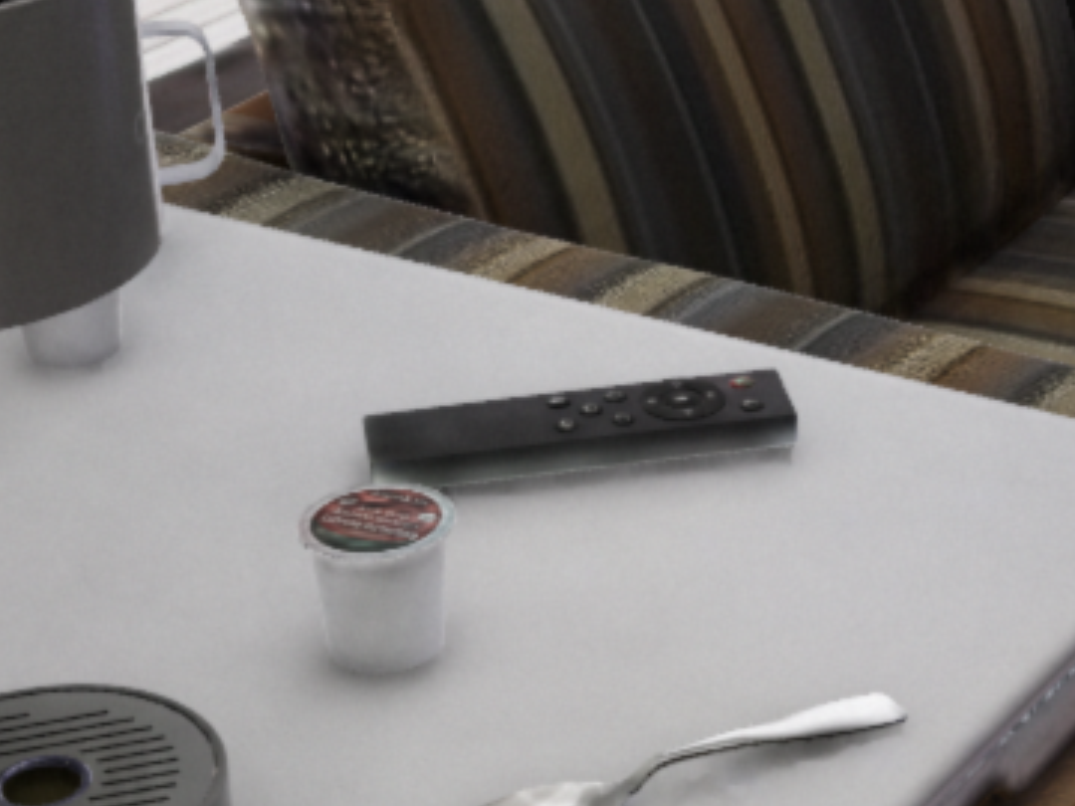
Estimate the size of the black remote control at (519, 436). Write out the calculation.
Actual size ~ 14.9 cm
Opposite edges: (368, 455), (791, 404)
Size in the image = sqrt((791 - 368)**2 + (455 - 404)**2) = 426 px
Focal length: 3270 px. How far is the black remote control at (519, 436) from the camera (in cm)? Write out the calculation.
Distance = focal length * actual size / size in the image = 3270 * 14.9 / 426 = 114.4 cm
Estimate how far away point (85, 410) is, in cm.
121.3
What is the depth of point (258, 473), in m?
1.159
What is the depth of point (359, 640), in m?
1.024
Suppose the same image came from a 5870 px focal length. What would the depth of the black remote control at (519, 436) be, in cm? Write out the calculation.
Distance = focal length * actual size / size in the image = 5870 * 14.9 / 426 = 205.3 cm
